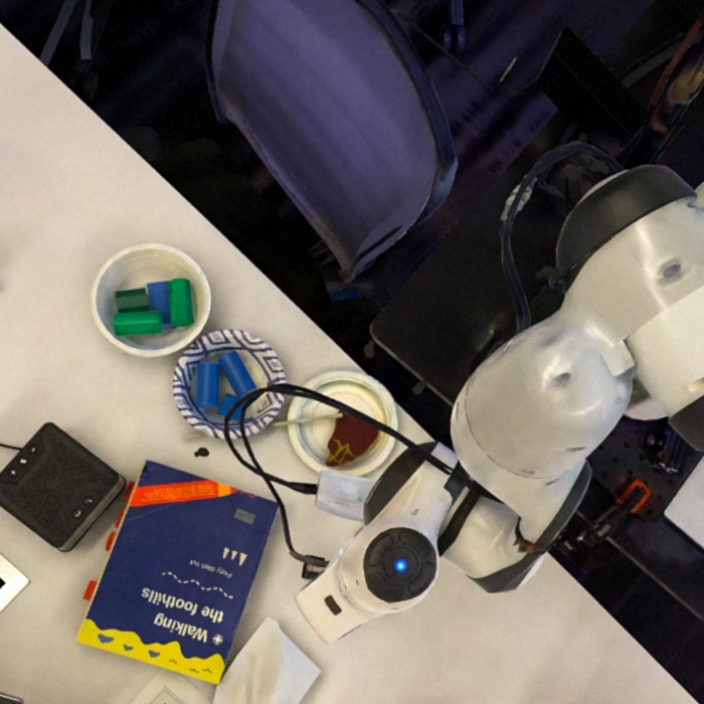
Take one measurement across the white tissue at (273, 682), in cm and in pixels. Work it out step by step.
Actual span ≈ 10.0 cm
Opposite edges: (236, 657), (300, 700)
Apparent span = √((300 − 236)² + (700 − 657)²) = 77 px
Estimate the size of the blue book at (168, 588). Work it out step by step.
Actual span ≈ 24.0 cm
Opposite edges: (144, 661), (205, 478)
Apparent span = √((205 − 144)² + (661 − 478)²) = 193 px
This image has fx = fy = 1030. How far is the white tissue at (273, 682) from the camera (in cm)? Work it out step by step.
Depth = focal length × actual span / apparent span = 1030 × 10.0 / 77 = 133.8 cm
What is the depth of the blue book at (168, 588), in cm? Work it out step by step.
Depth = focal length × actual span / apparent span = 1030 × 24.0 / 193 = 128.1 cm
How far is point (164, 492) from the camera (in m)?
1.340
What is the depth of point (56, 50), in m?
2.260
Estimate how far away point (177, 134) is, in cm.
227.4
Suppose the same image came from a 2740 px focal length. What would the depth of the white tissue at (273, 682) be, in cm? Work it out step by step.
Depth = focal length × actual span / apparent span = 2740 × 10.0 / 77 = 355.8 cm
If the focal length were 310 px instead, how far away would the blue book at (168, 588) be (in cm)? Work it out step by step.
Depth = focal length × actual span / apparent span = 310 × 24.0 / 193 = 38.5 cm
